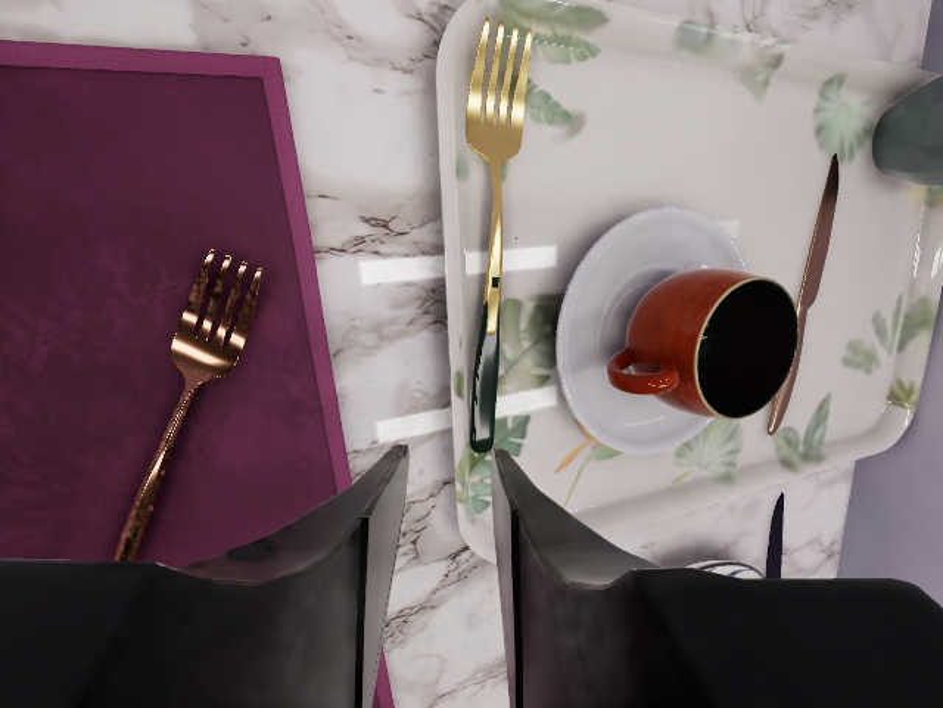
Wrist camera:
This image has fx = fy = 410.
The width across the orange-red cup at (710, 353) works out to 9 centimeters.
